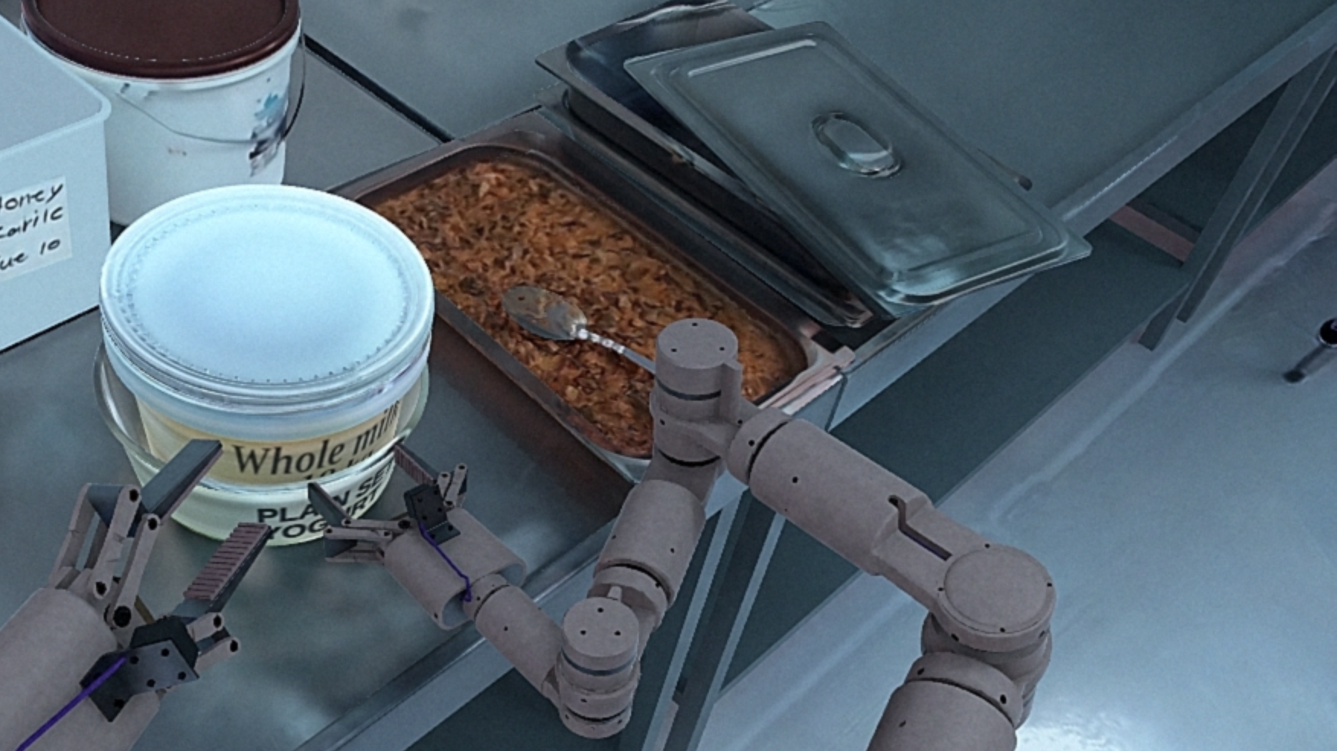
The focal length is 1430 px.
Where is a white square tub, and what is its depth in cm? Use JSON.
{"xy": [19, 195], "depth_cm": 133.9}
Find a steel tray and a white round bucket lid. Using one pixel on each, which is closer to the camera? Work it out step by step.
Steel tray: at (790, 282), depth ≈ 161.2 cm
White round bucket lid: at (296, 268), depth ≈ 127.5 cm
Comparison: 127.5 < 161.2
Answer: white round bucket lid
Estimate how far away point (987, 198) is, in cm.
163.4
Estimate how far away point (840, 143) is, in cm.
166.6
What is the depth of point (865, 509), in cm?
105.2
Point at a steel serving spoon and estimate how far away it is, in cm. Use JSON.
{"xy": [563, 328], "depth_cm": 153.1}
